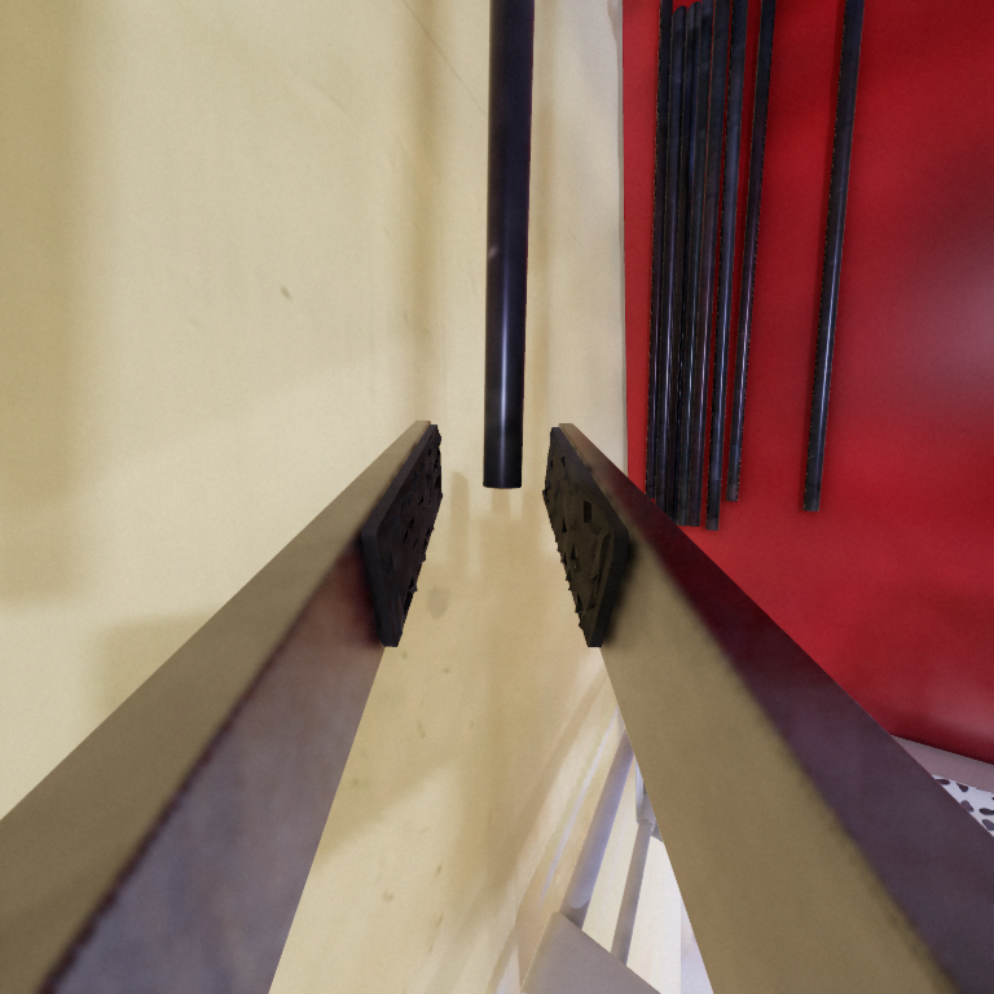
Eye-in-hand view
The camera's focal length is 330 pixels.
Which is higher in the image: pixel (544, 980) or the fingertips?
In the image, the fingertips appear higher than pixel (544, 980).
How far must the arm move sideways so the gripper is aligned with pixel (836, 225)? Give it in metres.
0.289 metres right.
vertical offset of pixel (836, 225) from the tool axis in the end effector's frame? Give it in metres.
The gripper should go 0.110 metres up.
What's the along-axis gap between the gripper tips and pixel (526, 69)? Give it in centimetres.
Approximately 1.8 centimetres.
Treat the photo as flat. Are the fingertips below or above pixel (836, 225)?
In the photo, the fingertips are below pixel (836, 225).
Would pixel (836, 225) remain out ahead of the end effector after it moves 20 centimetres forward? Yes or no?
Yes
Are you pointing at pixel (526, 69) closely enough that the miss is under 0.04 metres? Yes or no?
No
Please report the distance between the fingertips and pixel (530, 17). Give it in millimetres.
96 millimetres from the fingertips.
